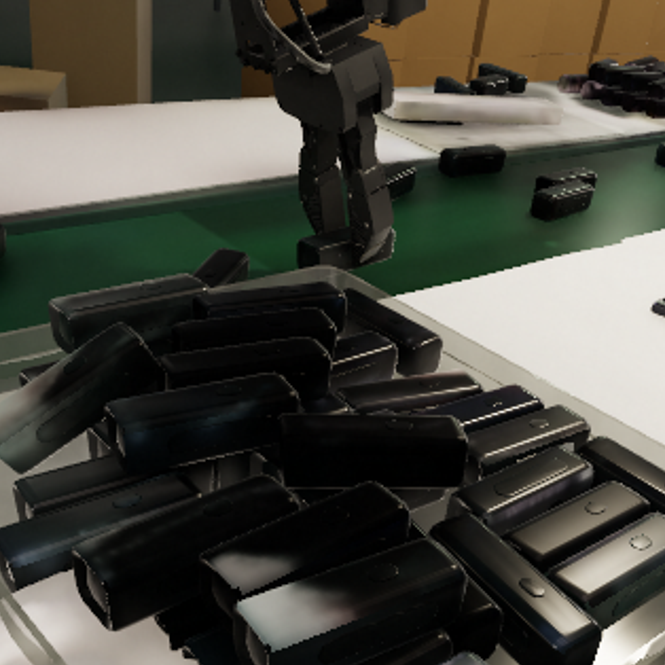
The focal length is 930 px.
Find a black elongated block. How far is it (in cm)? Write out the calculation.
Location: (651, 545)
Endpoints: (607, 537), (649, 601)
Size in the image = √((649 − 607)² + (601 − 537)²) = 77 px
Real size ≈ 3.9 cm
Distance from the camera = focal length × real size / size in the image = 930 × 3.9 / 77 = 47.1 cm
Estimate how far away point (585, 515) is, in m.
0.488
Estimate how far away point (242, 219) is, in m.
0.965
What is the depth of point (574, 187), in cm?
111.9
